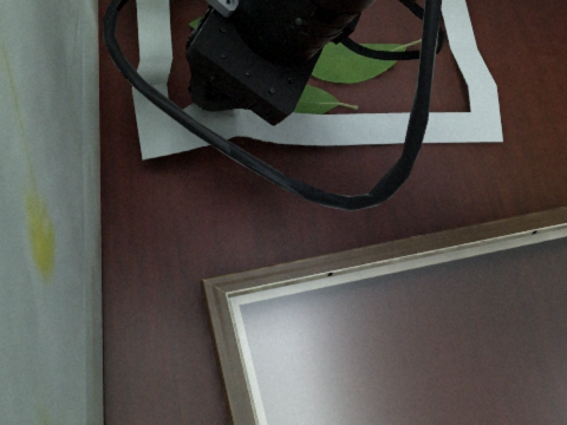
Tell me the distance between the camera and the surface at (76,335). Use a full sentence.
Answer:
From the look of it, the surface at (76,335) is 36.8 cm from the camera.
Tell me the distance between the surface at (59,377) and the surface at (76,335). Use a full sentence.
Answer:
The segment joining the surface at (59,377) and the surface at (76,335) has a length of 4.7 cm.
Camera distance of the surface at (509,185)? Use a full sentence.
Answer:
The camera sees the surface at (509,185) at a depth of 52.3 cm.
